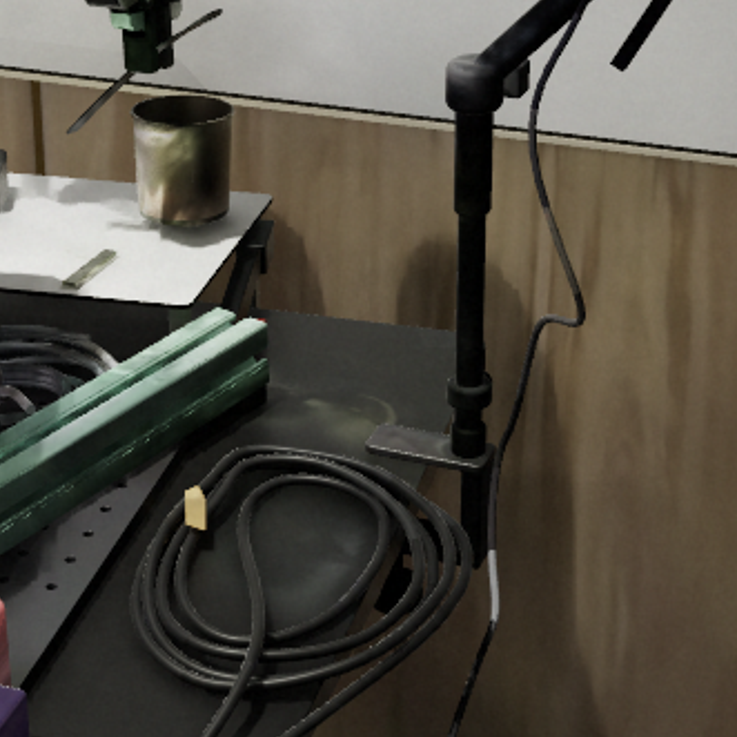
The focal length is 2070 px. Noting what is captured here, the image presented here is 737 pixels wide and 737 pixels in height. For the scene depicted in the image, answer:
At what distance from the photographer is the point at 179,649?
0.994 metres

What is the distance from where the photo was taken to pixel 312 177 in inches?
65.58

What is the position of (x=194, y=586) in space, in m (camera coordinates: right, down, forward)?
(-0.087, 0.109, 1.042)

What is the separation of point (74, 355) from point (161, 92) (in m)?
0.519

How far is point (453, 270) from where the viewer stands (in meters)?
1.665

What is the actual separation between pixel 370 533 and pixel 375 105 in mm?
606

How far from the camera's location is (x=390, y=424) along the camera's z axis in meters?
1.195

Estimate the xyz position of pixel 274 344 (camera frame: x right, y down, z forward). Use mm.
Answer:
(-58, -15, 1287)

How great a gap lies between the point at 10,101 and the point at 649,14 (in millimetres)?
826

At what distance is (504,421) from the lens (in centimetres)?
171.3

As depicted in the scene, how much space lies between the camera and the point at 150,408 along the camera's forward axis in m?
1.121

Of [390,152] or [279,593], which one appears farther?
[390,152]

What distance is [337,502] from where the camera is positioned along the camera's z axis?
43.96 inches

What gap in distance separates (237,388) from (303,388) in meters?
0.060

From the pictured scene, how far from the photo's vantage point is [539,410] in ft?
5.571
